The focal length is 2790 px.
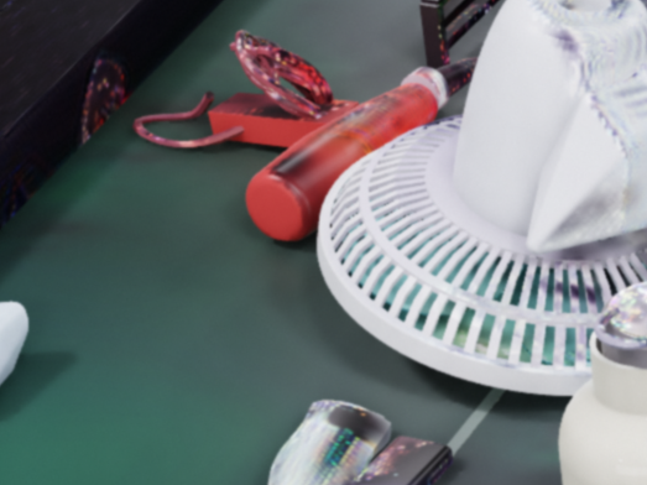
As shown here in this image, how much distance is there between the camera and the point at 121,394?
132.4cm

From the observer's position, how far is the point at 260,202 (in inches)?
55.83

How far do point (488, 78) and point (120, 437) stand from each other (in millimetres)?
237

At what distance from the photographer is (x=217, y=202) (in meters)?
1.478

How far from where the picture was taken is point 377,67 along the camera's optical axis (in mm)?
1597

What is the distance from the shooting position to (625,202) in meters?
1.234

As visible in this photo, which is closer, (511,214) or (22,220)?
(511,214)

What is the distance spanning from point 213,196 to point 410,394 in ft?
0.767

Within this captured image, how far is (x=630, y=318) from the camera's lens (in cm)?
107.5

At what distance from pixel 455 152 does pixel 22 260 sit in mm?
252

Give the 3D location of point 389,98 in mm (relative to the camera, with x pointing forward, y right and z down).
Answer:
(1483, 35, -76)

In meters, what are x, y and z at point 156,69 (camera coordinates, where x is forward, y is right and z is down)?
(1.627, -0.097, -0.100)

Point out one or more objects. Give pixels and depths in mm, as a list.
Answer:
- white desk fan (616, 170): 1227 mm

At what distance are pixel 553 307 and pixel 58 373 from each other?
0.252 metres

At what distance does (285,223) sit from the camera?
4.641ft

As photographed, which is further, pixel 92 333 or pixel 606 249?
pixel 92 333

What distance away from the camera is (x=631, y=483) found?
3.526 feet

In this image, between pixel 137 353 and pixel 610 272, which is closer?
pixel 610 272
